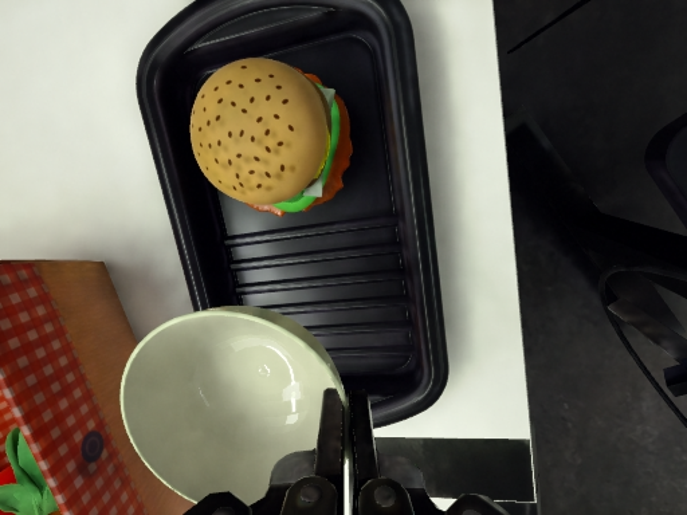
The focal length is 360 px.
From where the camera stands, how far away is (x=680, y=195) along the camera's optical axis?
0.190 metres

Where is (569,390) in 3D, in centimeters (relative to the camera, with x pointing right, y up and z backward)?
(62.4, -36.8, -99.9)

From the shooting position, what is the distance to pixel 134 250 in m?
0.262

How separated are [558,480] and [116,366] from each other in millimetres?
1284

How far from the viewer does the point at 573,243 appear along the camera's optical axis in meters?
0.906

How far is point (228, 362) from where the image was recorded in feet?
0.505

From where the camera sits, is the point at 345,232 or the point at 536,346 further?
the point at 536,346

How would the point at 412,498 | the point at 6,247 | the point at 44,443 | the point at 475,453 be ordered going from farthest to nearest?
the point at 6,247, the point at 475,453, the point at 44,443, the point at 412,498

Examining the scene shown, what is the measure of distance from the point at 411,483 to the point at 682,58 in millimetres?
1096

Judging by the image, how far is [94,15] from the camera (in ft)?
0.739

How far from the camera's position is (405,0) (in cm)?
19.0

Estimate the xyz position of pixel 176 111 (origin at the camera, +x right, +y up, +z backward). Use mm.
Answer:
(-98, 85, -212)

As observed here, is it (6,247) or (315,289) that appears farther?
(6,247)

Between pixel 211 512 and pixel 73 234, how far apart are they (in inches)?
10.58

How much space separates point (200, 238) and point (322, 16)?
14.0 centimetres

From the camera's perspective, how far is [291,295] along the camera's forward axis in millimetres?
242

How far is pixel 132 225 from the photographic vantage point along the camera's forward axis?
0.843 feet
